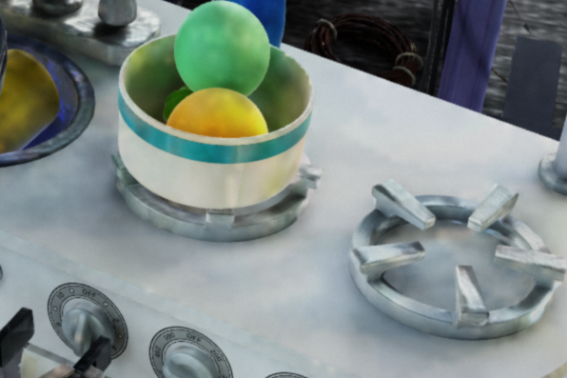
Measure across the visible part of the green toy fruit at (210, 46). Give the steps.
Actual size ≈ 6.1 cm
Edges: (174, 43), (270, 52)
Size in the image = √((270 − 174)² + (52 − 43)²) = 96 px
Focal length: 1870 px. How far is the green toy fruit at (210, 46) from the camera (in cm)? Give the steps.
Distance = focal length × actual size ÷ size in the image = 1870 × 6.1 ÷ 96 = 118.8 cm
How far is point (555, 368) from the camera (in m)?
1.123
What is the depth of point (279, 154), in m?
1.152
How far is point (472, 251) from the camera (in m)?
1.205
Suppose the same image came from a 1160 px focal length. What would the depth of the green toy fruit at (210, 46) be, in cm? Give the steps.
Distance = focal length × actual size ÷ size in the image = 1160 × 6.1 ÷ 96 = 73.7 cm
